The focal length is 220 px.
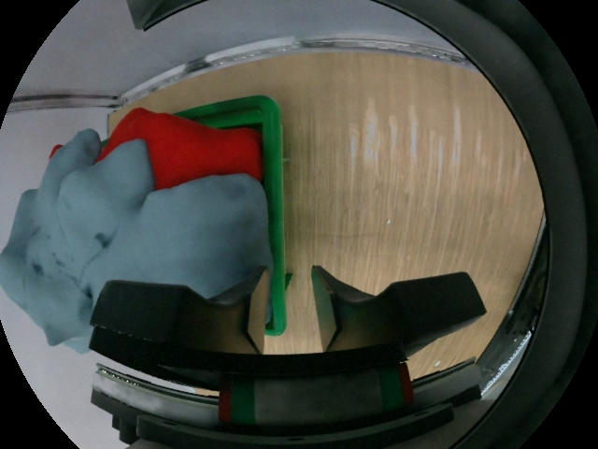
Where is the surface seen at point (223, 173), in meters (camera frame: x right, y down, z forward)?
(-0.051, -0.035, 0.139)

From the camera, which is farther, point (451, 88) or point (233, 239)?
point (451, 88)

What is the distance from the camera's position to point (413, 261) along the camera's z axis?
0.734ft

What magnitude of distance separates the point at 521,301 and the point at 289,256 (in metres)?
0.37

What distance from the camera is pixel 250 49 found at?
0.21 m

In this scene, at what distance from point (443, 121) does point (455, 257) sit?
0.16 m

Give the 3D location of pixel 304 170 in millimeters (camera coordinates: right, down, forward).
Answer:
(5, -56, 220)

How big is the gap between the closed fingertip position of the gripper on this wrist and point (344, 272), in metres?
0.12

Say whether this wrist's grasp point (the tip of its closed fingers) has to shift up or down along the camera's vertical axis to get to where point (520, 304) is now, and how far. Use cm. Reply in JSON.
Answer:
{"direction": "down", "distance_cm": 9.7}

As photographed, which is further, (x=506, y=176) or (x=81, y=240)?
(x=506, y=176)

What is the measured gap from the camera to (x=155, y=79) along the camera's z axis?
0.25m

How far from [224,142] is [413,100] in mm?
182

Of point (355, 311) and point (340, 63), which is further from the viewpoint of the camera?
point (340, 63)

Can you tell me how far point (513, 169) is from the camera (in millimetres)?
159

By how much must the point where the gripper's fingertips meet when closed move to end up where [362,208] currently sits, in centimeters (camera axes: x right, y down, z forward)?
(7.2, -4.4, 7.6)

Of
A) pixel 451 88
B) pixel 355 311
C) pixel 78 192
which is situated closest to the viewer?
pixel 355 311

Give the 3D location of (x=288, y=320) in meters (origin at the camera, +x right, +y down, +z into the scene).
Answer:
(-0.016, 0.138, 0.292)

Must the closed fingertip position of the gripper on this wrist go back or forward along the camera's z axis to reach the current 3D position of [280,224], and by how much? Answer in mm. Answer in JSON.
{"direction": "forward", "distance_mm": 38}

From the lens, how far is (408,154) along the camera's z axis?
190 millimetres

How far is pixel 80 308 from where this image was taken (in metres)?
0.09

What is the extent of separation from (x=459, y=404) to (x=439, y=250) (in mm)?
232

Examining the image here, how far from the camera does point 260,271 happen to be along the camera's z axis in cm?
12.7

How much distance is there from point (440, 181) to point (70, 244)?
323mm

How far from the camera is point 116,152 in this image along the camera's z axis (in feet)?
0.34

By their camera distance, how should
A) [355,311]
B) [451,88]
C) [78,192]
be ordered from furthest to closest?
1. [451,88]
2. [78,192]
3. [355,311]

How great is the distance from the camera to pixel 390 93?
17.4 centimetres

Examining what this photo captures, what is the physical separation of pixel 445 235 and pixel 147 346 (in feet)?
0.86
